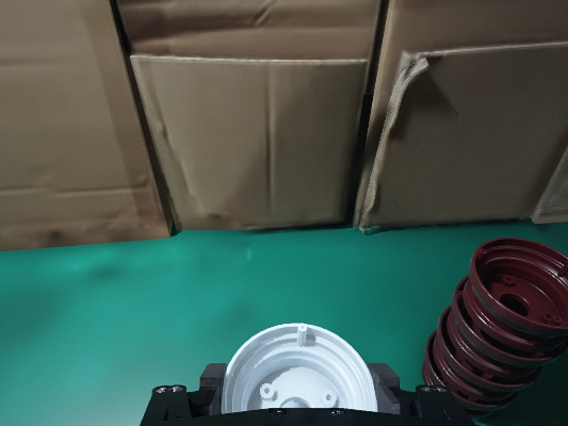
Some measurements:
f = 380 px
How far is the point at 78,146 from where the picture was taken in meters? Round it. 0.30 meters.
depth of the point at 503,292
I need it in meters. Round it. 0.22 meters.
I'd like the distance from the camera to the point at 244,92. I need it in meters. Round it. 0.28 meters.
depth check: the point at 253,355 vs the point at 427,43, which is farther The point at 427,43.
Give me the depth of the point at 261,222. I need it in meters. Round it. 0.38 meters.
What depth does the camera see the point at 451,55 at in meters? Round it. 0.28 meters.
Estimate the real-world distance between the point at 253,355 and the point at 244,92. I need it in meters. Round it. 0.19 meters.
